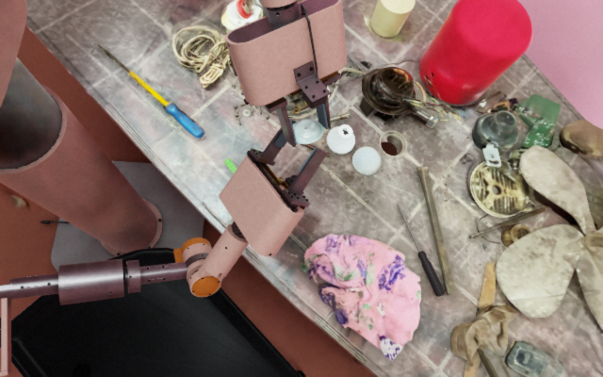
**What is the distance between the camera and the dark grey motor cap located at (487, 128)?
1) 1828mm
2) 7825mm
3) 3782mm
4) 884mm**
4) 884mm

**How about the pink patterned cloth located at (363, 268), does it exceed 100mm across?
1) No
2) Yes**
2) Yes

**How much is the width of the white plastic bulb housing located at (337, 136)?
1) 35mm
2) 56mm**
2) 56mm

